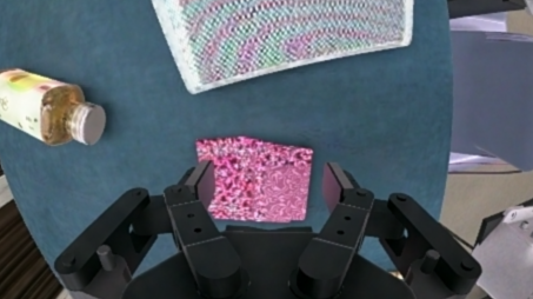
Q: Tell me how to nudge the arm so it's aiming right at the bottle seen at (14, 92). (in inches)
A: It needs 11.1 inches to the left and 2.6 inches up.
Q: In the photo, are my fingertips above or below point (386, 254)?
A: The fingertips appear above point (386, 254) in the photo.
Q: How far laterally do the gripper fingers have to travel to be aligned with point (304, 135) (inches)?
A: Roughly 1.4 inches to the right for point (304, 135).
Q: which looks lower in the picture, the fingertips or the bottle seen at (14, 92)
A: The fingertips are lower in the picture.
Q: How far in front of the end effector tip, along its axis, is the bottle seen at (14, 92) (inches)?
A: Estimated 1.8 inches.
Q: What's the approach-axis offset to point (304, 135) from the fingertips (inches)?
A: I'd say 4.2 inches.
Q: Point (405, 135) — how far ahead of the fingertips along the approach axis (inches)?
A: Point (405, 135) is 4.2 inches ahead.
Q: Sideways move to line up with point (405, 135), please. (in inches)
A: It comes to 5.9 inches to the right.
